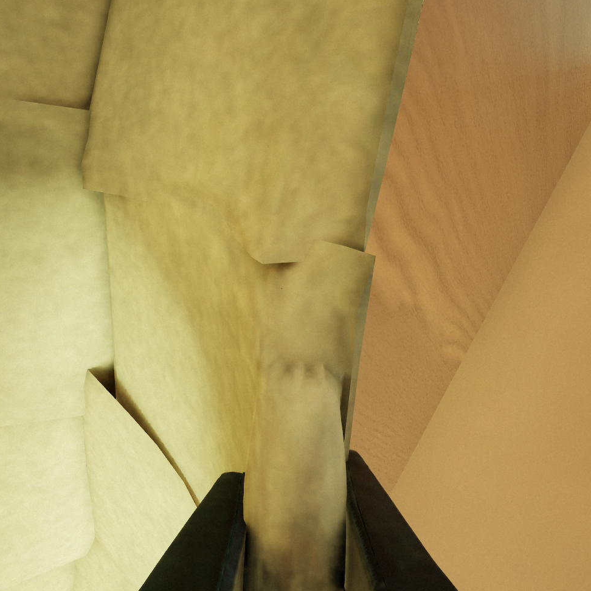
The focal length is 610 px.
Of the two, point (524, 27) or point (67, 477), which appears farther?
point (524, 27)

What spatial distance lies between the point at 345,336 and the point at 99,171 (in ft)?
0.27

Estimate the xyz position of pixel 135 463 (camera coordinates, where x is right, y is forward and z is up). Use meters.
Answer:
(-0.040, 0.155, -0.042)

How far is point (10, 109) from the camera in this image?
0.13 metres

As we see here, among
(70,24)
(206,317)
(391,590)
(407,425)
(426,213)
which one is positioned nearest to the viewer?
(391,590)

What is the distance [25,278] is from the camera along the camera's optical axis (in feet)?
0.47

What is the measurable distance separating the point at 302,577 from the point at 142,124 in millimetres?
94

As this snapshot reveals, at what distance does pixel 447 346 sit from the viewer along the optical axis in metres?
0.47

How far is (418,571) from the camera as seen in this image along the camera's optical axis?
61mm

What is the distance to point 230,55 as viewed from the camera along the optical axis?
0.11 meters

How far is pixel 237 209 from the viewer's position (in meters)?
0.10

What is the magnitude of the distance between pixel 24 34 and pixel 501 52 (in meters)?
0.30

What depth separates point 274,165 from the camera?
92 millimetres

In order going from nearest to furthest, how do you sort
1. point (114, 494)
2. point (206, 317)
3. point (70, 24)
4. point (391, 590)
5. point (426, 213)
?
point (391, 590) → point (206, 317) → point (70, 24) → point (114, 494) → point (426, 213)

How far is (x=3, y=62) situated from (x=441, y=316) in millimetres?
358

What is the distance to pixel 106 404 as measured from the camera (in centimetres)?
15.8

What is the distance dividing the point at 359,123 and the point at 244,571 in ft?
0.20

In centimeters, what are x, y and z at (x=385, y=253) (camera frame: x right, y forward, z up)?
(4.9, 33.5, 2.3)

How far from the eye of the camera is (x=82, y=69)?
13.8 cm

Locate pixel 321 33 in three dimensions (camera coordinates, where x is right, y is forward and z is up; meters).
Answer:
(0.004, 0.096, 0.041)

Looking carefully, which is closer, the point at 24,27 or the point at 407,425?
the point at 24,27

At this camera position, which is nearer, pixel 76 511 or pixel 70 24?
pixel 70 24

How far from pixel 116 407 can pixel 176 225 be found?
0.198 ft
